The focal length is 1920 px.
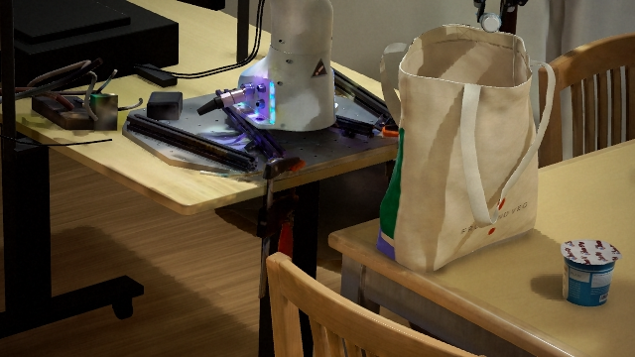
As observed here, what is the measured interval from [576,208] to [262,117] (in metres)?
0.59

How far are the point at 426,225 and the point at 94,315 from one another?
170.7 centimetres

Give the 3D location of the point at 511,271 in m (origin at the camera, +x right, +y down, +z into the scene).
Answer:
(0.324, 0.155, 3.216)

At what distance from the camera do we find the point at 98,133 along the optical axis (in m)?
3.53

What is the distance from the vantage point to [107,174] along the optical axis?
3388mm

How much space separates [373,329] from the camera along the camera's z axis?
2.80 m

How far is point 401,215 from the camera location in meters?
3.17

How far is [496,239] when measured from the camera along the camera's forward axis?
329.0 centimetres

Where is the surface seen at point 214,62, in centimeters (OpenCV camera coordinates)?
(-20.9, -23.6, 392.2)

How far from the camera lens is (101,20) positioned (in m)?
3.81

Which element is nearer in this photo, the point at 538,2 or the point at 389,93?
the point at 389,93

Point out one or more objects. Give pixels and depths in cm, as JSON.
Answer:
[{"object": "white canvas tote bag", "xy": [444, 127], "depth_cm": 308.9}]

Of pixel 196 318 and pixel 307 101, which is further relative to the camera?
pixel 196 318

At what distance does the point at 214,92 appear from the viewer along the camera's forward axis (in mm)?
3757

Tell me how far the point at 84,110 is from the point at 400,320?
141.1 cm

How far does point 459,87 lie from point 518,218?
0.33 m

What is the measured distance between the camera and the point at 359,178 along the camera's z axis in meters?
4.83

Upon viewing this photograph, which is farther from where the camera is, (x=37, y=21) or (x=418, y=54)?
(x=37, y=21)
